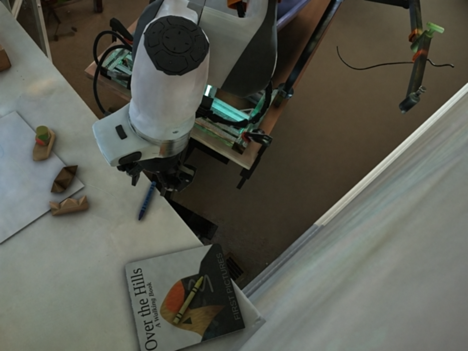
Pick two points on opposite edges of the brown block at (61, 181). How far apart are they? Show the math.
Actual size ≈ 6.0 cm
Opposite edges: (55, 192), (72, 165)
Size in the image = sqrt((72 - 55)^2 + (192 - 165)^2) = 32 px
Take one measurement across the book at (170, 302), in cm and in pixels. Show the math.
Actual size ≈ 18.0 cm
Opposite edges: (133, 311), (233, 288)
Size in the image = sqrt((233 - 133)^2 + (311 - 288)^2) = 103 px
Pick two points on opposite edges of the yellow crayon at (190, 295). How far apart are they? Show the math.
Actual size ≈ 9.2 cm
Opposite edges: (174, 323), (202, 276)
Size in the image = sqrt((202 - 174)^2 + (323 - 276)^2) = 55 px
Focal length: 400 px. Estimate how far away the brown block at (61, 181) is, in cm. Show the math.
Depth = focal length * actual size / size in the image = 400 * 6.0 / 32 = 75.0 cm
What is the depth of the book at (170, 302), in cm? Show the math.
Depth = focal length * actual size / size in the image = 400 * 18.0 / 103 = 69.9 cm
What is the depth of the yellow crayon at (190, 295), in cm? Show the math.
Depth = focal length * actual size / size in the image = 400 * 9.2 / 55 = 66.9 cm
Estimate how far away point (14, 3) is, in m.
1.363
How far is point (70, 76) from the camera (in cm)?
216.0
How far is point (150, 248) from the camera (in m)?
0.740
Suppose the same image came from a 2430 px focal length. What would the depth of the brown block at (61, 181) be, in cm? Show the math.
Depth = focal length * actual size / size in the image = 2430 * 6.0 / 32 = 455.6 cm
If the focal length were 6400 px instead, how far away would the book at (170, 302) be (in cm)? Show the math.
Depth = focal length * actual size / size in the image = 6400 * 18.0 / 103 = 1118.4 cm
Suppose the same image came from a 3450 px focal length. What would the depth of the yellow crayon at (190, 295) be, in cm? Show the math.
Depth = focal length * actual size / size in the image = 3450 * 9.2 / 55 = 577.1 cm
